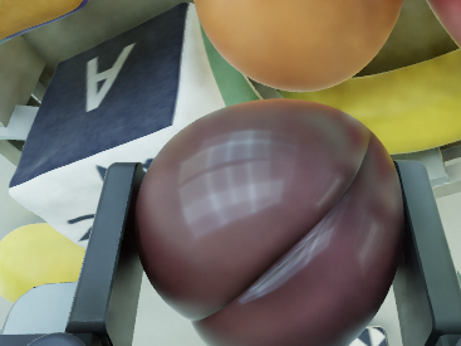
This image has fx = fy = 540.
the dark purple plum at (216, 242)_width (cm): 5.0
